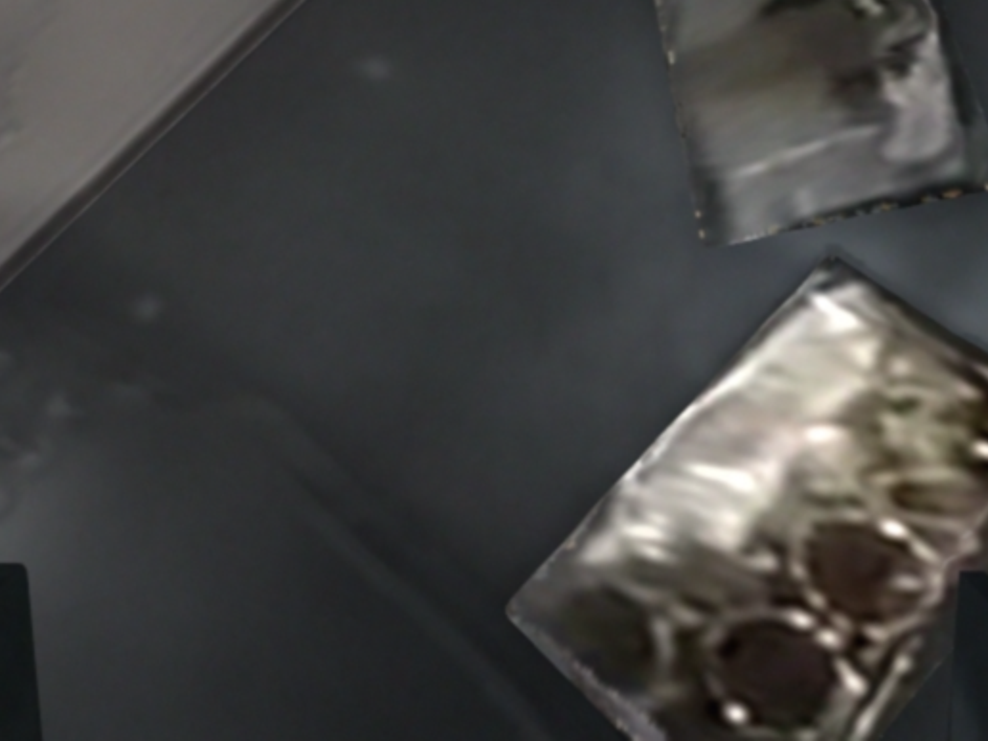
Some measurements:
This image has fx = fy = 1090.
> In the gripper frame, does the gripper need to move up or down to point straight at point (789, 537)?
In the gripper's own frame, the vertical direction toward point (789, 537) is down.
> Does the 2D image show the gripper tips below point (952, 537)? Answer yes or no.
Yes.
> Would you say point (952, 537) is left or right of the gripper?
Right, no doubt.
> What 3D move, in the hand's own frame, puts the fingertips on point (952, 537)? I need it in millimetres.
Go 62 mm to the right, 12 mm down and 64 mm forward.
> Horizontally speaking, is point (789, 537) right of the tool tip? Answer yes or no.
Yes
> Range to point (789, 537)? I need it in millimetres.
It's roughly 159 mm from the lens.
